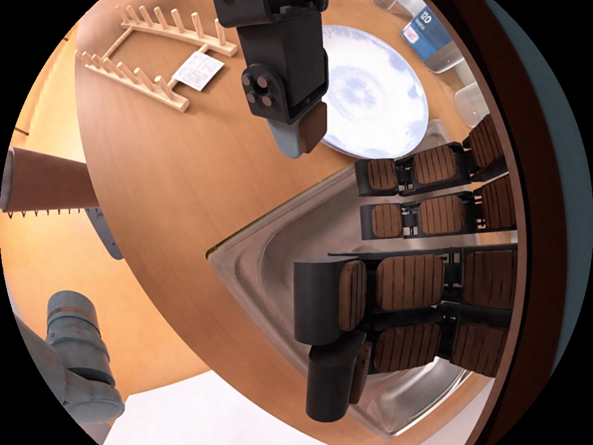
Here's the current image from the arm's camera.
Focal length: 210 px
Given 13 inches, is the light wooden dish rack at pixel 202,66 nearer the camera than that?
yes

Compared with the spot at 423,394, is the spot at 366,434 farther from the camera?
no

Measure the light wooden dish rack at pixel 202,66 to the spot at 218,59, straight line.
1.1 inches

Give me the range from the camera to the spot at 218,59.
8.0 inches

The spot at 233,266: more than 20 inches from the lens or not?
no

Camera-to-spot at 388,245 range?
18.2 inches

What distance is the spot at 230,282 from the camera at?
9.0 inches

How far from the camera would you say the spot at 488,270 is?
1.7 inches

